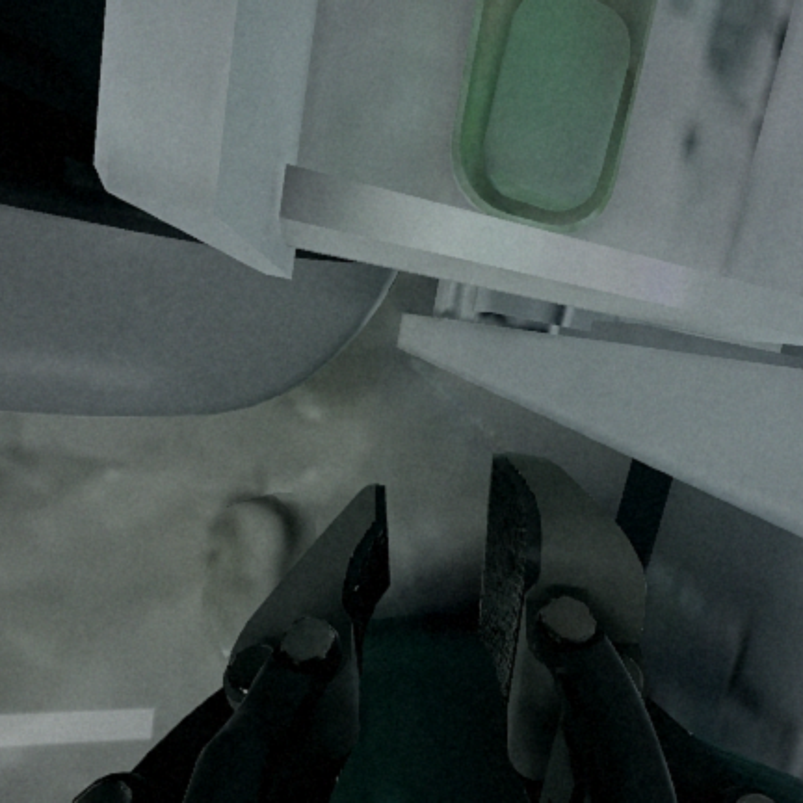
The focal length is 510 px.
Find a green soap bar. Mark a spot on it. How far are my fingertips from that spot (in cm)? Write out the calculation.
Where the fingertips would meet: pixel (437, 493), depth: about 13.2 cm
Green soap bar: pixel (547, 71), depth: about 20.8 cm
Ahead = object depth - fingertip depth = 20.8 - 13.2 = 7.6 cm
Right of the fingertips: about 4.5 cm
Down from the fingertips: about -15.8 cm
Straight-line distance = sqrt(ahead^2 + right^2 + down^2) = sqrt(7.6^2 + 4.5^2 + (-15.8)^2) = 18.1 cm
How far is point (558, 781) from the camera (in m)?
0.072
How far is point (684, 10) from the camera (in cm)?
24.6
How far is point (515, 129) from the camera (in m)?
0.210
